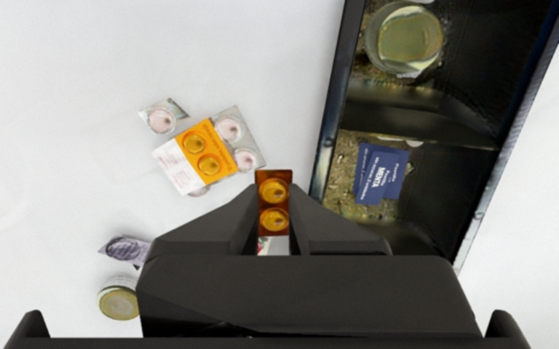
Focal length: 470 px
point-to-point distance the blue pill pack near 378,184–the pink pill near 166,120 - 4 inches
lens-to-pink pill near 166,120 distance - 9 inches
